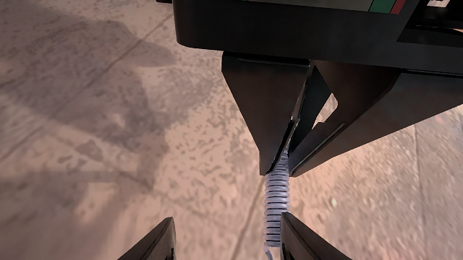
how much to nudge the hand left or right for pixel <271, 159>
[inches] right: 0.8 inches
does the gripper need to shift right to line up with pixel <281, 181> yes
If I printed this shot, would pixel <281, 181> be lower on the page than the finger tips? no
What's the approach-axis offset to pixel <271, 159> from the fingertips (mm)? roughly 9 millimetres
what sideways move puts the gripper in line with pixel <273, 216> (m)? right: 0.023 metres
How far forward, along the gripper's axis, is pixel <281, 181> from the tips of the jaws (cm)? roughly 1.7 centimetres
